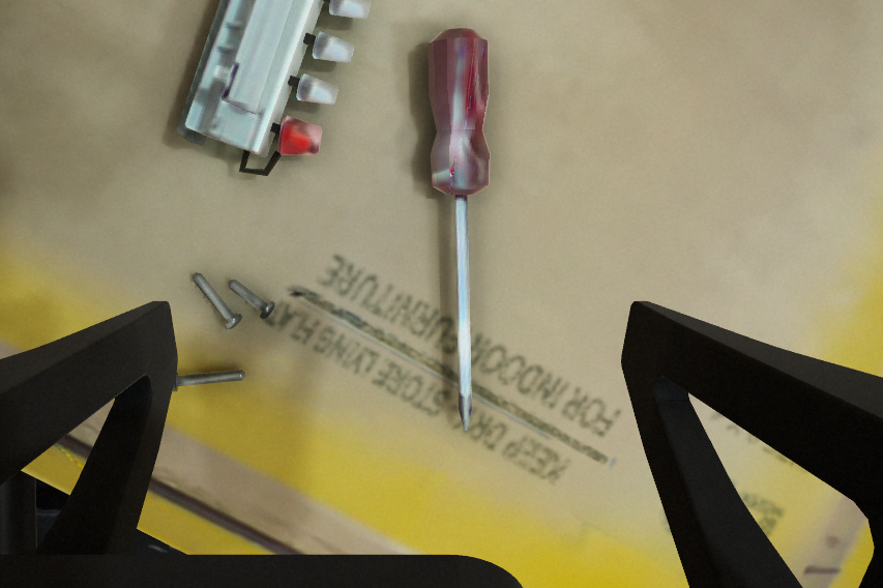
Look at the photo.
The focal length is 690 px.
**In this picture, how far from the camera is the screwdriver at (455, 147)?**
23.2 cm

**Do you know how far the fingertips are from the spot at (673, 238)?**
16.6 cm

**am I lined up on the screwdriver to within 1 cm**
no

**The spot at (690, 252) is how far from the camera?**
25.7 cm

**The gripper needs to line up with the spot at (690, 252); what side-to-side move does that take?**
right by 11.2 cm

